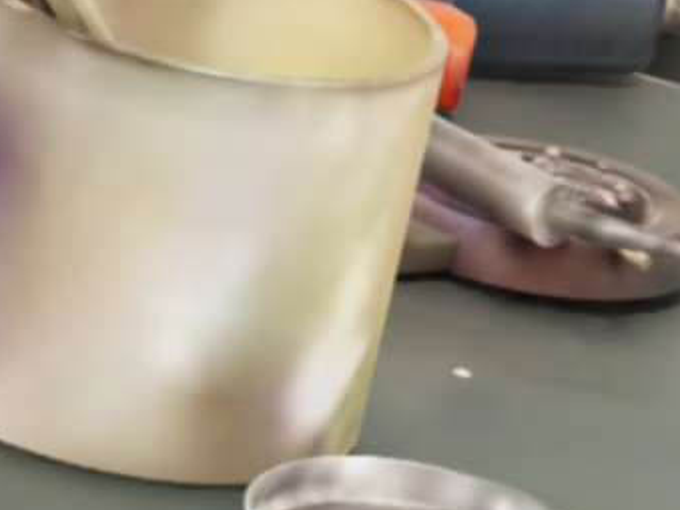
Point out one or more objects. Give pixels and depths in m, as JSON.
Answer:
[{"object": "tan cup", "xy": [135, 322], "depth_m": 0.940}]

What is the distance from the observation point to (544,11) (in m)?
1.212

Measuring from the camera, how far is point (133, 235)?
93.5 centimetres

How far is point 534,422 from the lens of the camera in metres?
1.020

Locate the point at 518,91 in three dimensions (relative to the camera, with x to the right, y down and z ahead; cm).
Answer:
(4.0, -3.6, 121.2)

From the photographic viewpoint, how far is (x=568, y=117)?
1.202 meters

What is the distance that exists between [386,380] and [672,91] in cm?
23.2

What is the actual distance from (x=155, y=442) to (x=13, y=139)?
2.30 inches

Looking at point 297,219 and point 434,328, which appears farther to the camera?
point 434,328

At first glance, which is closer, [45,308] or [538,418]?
[45,308]

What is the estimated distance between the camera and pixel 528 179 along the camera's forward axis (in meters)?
1.071

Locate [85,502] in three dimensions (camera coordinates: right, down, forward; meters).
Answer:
(-0.044, 0.043, 0.937)

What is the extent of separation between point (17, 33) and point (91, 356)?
5.7 cm

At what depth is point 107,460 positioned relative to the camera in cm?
94.9

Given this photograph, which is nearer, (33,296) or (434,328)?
(33,296)

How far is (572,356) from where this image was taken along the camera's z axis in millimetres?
1059

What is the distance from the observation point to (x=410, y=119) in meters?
0.952

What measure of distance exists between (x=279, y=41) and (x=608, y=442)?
9.7 centimetres
